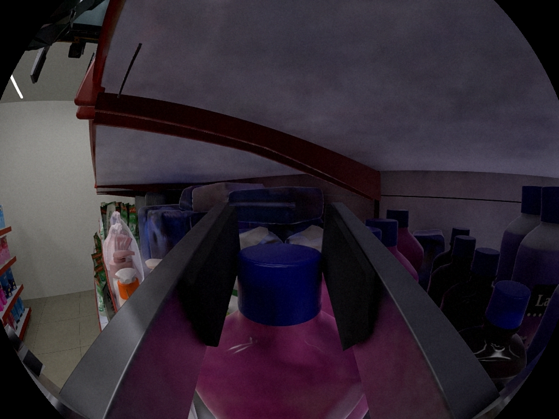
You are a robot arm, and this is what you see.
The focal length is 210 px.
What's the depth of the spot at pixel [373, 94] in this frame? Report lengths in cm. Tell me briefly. 9.0 cm.
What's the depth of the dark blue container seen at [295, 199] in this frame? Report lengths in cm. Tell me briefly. 41.4 cm.
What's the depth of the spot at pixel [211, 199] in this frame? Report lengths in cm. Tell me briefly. 48.8 cm.
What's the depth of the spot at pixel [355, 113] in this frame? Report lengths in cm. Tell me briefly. 11.9 cm.
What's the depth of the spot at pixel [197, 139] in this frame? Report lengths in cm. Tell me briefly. 12.5 cm.
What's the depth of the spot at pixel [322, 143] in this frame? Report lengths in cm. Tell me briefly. 21.2 cm.
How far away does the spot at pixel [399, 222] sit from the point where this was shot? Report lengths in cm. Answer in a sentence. I'd say 21.7 cm.
